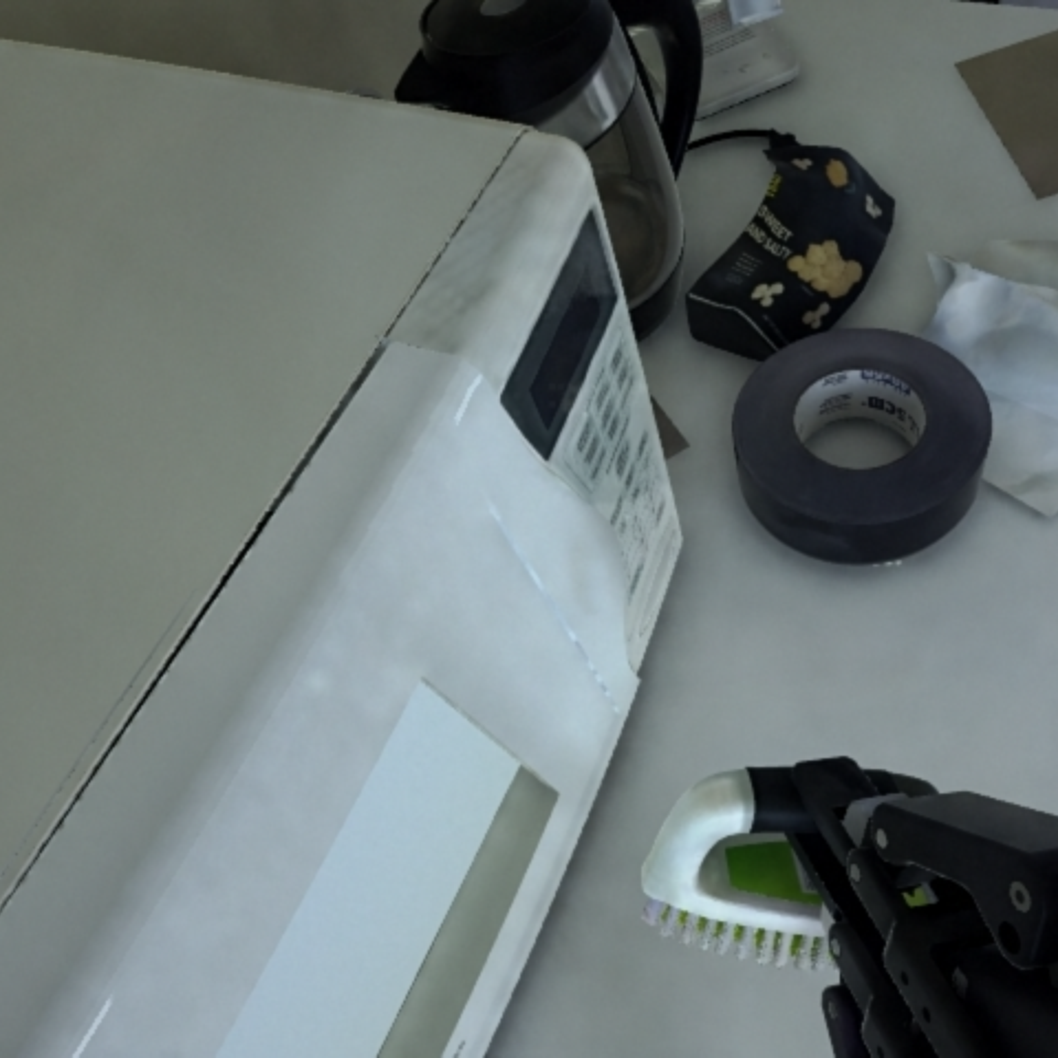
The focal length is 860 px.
> Edge to edge, how wide is the dark tape roll (centimetres)? Just the number.
14.6
> how far is the black popcorn bag near <768, 298> from the scrubbing brush near <713, 840> in real life
Measure in centimetres. Just the number.
41.3
> Please report the distance between the lens and the black popcorn bag. Measure in centimetres. Just the number.
58.2
> Which is the more distant of the dark tape roll and the flat brown rectangle near <1037, 82>?
flat brown rectangle
> Which of the white napkin near <1019, 333> and the scrubbing brush is at the greater distance from the camera?
white napkin
